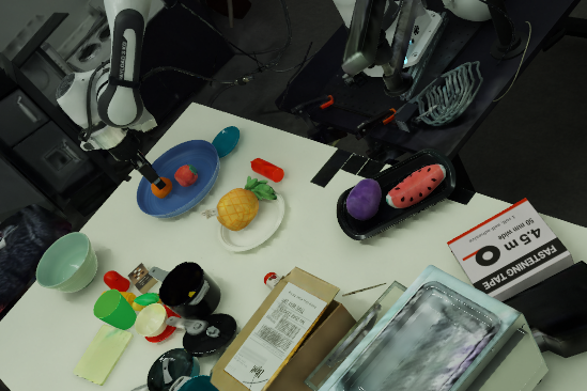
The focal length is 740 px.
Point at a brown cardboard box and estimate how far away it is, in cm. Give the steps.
Location: (277, 339)
Endpoints: (250, 319), (314, 368)
Apparent span = sqrt((314 - 250)^2 + (368 - 319)^2) = 81 px
Real span: about 15.5 cm
Depth = focal length * real span / apparent span = 740 * 15.5 / 81 = 141.6 cm
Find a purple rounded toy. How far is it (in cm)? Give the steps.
Location: (361, 194)
Endpoints: (358, 220), (368, 178)
Apparent span = sqrt((368 - 358)^2 + (220 - 178)^2) = 43 px
Real span: about 8.7 cm
Depth = focal length * real span / apparent span = 740 * 8.7 / 43 = 149.7 cm
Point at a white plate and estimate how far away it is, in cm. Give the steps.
Location: (256, 232)
Endpoints: (221, 244), (284, 206)
Apparent span = sqrt((284 - 221)^2 + (244 - 206)^2) = 74 px
Real span: about 17.0 cm
Depth = focal length * real span / apparent span = 740 * 17.0 / 74 = 170.0 cm
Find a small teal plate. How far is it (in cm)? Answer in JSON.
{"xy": [229, 137], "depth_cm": 194.3}
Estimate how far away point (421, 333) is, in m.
1.095
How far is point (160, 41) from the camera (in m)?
3.459
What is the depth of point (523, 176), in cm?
241.2
